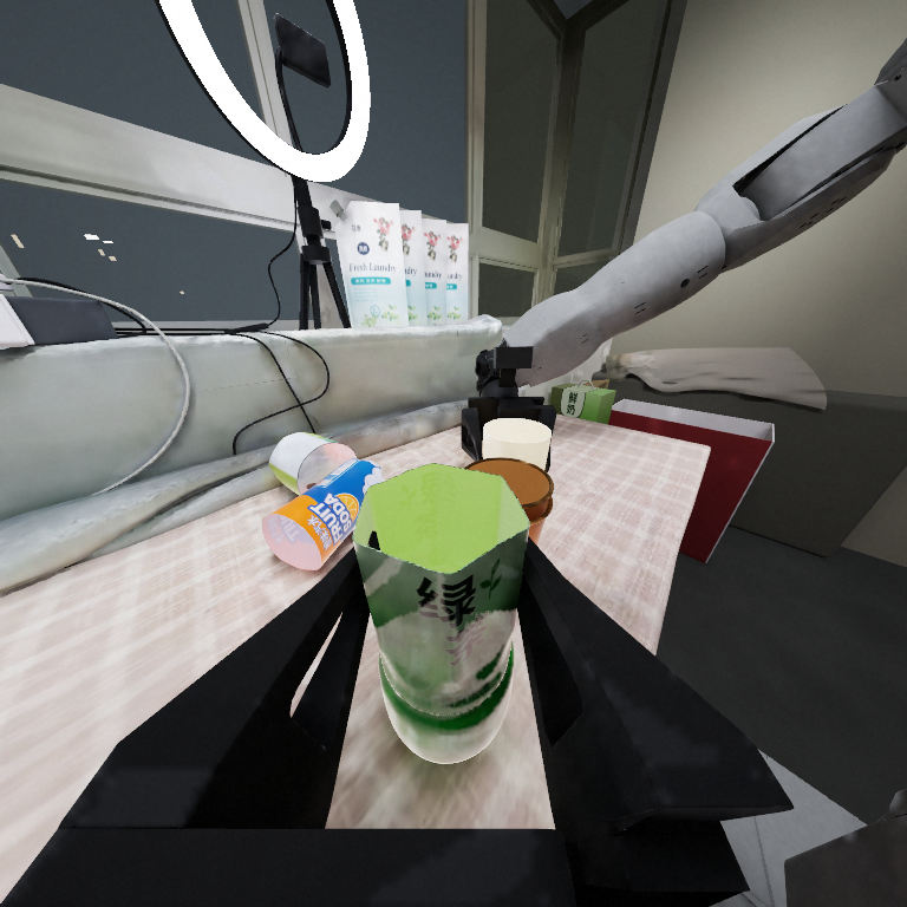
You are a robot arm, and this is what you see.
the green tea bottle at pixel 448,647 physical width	6 centimetres
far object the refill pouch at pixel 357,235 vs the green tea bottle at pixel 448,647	the refill pouch
